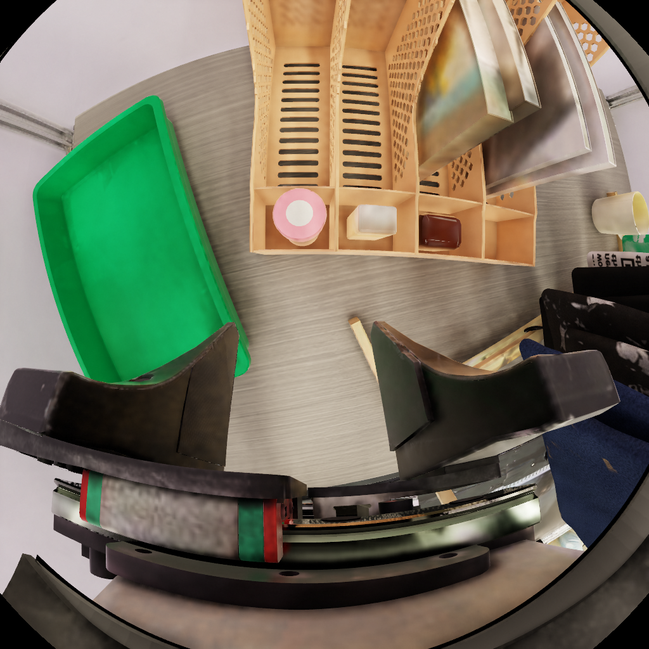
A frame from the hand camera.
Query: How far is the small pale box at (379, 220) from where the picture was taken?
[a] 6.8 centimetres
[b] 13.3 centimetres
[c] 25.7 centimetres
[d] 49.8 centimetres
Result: [c] 25.7 centimetres
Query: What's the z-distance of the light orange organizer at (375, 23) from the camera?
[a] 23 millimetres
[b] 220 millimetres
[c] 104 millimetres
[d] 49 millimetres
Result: [b] 220 millimetres
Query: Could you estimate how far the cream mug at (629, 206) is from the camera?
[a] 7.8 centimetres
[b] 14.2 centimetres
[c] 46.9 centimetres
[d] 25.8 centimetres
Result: [d] 25.8 centimetres
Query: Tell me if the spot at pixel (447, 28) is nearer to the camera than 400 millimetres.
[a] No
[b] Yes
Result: [b] Yes
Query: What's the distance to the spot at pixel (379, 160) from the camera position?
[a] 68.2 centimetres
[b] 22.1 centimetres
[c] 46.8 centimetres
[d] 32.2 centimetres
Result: [d] 32.2 centimetres
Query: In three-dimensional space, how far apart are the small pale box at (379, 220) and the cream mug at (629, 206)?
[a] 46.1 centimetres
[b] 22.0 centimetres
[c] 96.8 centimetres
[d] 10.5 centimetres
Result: [a] 46.1 centimetres
